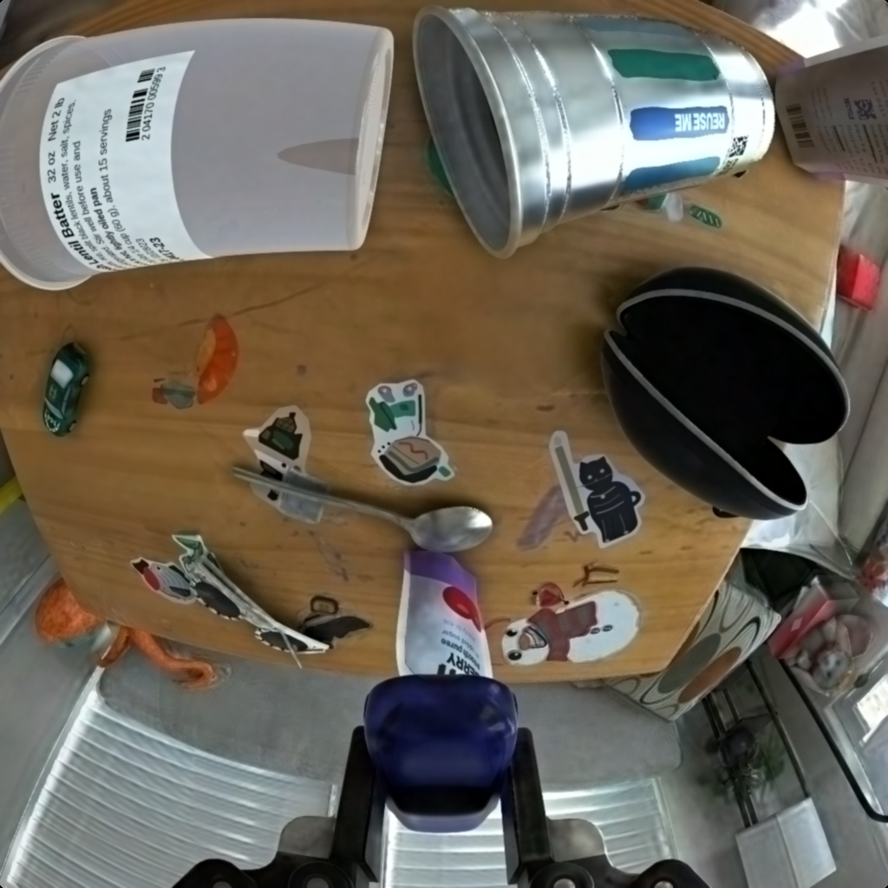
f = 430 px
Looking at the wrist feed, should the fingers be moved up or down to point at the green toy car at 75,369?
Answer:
up
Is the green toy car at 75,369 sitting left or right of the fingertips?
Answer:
left
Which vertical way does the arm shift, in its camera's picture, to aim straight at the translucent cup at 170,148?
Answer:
up
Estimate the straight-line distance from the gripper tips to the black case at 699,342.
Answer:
8.6 inches
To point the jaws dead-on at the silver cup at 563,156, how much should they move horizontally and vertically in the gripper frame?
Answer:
right by 1.3 inches / up by 5.8 inches
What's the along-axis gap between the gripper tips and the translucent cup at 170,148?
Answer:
1.6 inches
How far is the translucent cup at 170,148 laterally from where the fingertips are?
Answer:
left by 3.0 inches
